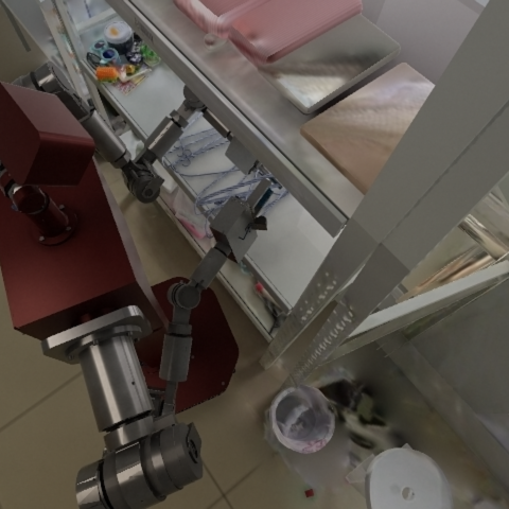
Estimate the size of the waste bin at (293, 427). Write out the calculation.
Real size ≈ 23.7 cm
Edges: (279, 441), (324, 396)
Size in pixels = √((324 - 279)² + (441 - 396)²) = 64 px
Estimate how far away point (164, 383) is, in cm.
152.8
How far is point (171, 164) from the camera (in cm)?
115.2
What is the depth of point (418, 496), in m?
1.211
